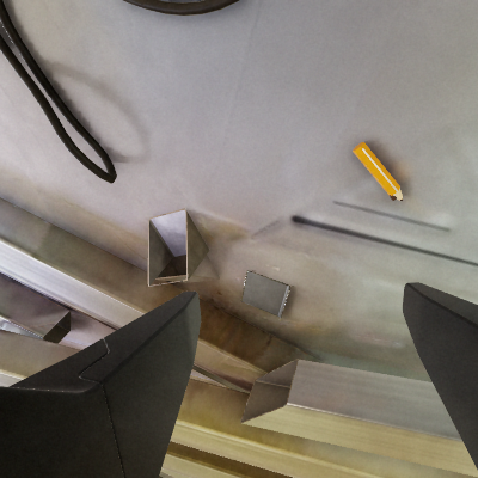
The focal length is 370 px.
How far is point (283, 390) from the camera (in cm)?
35.5
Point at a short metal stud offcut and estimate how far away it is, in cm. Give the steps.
Position in the image: (171, 227)
Edge pixels: (148, 247), (207, 247)
Size in the image = 207 - 148 = 59 px
Physical size ≈ 5.6 cm
Depth = focal length · physical size / size in the image = 370 · 5.6 / 59 = 35.1 cm
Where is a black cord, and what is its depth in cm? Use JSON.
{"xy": [40, 98], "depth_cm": 27.2}
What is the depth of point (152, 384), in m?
0.076
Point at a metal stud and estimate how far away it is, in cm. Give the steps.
Position in the image: (316, 388)
Edge pixels: (360, 450), (378, 373)
Size in the image = √((378 - 360)² + (450 - 373)²) = 79 px
Physical size ≈ 6.3 cm
Depth = focal length · physical size / size in the image = 370 · 6.3 / 79 = 29.5 cm
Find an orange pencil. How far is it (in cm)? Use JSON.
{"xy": [363, 148], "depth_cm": 24.6}
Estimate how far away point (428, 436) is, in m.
0.269
